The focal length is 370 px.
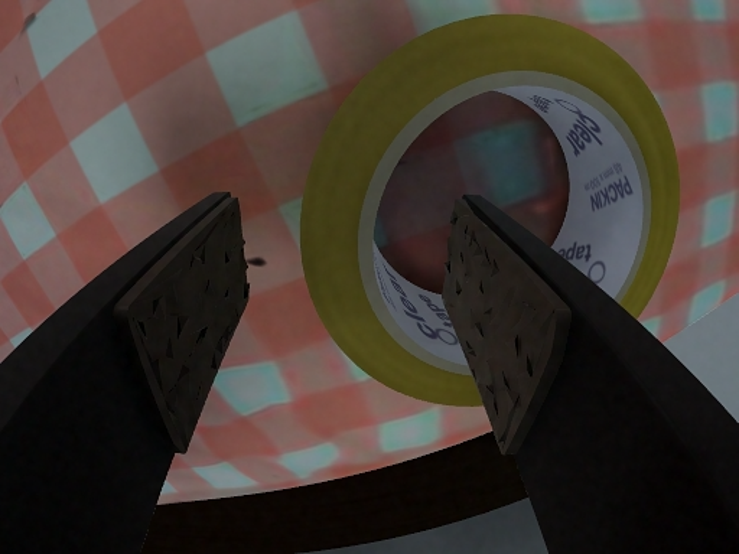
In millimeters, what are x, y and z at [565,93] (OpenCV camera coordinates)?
(44, -42, 70)

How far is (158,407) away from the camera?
0.126 feet

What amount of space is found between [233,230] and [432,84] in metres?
0.050

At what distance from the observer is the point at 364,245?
84 millimetres

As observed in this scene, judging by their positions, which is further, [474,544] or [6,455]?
[474,544]

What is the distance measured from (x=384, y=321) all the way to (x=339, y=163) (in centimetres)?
4.0

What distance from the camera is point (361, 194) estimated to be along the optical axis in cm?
7.8

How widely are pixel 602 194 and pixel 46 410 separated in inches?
5.30

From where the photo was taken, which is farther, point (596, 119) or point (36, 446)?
point (596, 119)

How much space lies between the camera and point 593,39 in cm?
6.3

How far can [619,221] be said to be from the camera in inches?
3.74

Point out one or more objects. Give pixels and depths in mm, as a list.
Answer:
- large yellow tape roll [640, 222]: 85 mm

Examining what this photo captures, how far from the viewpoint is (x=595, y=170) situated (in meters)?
0.100

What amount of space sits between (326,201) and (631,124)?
3.08 inches

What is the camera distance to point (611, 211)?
0.099 m

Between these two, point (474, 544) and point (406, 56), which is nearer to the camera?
point (406, 56)

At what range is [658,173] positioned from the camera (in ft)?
0.255

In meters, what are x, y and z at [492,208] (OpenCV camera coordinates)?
(0.023, -0.013, 0.067)
